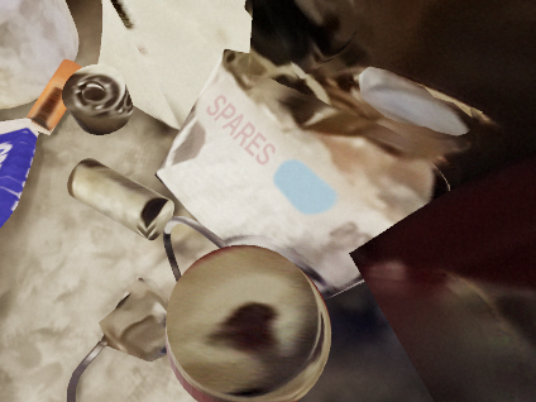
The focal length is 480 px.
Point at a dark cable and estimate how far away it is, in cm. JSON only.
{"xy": [71, 395], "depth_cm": 30.0}
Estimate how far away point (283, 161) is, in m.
0.283
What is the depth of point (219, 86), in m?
0.305
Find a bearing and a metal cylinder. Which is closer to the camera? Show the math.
Bearing: pixel (96, 90), depth ≈ 37.7 cm
Metal cylinder: pixel (119, 192), depth ≈ 32.2 cm
Depths: 32.2 < 37.7
Closer to the camera: metal cylinder
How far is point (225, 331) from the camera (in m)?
0.179
